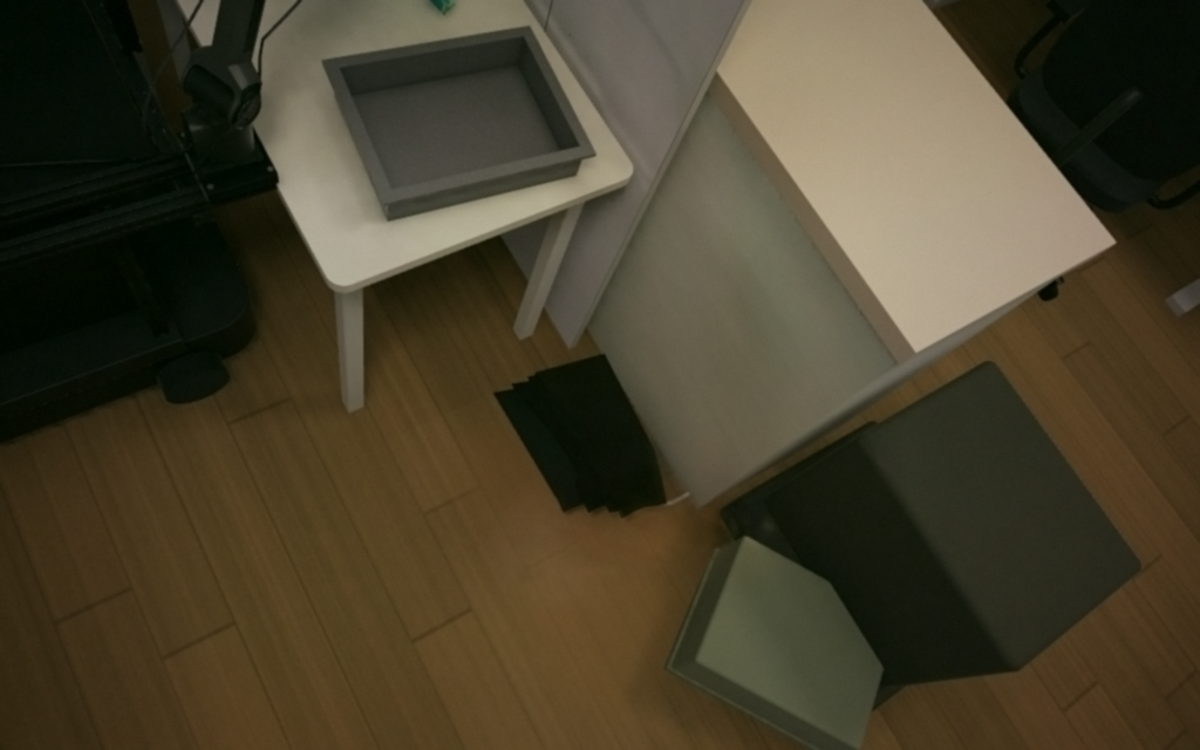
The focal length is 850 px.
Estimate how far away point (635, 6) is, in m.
1.43
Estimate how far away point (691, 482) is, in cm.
212.7
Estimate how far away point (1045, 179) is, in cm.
152.1
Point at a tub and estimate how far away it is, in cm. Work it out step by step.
Location: (411, 100)
Opposite edges: (352, 141), (563, 90)
Span in the image = √((563 − 352)² + (141 − 90)²) = 217 px
True span ≈ 38.4 cm
Distance = focal length × true span ÷ span in the image = 850 × 38.4 ÷ 217 = 150.4 cm
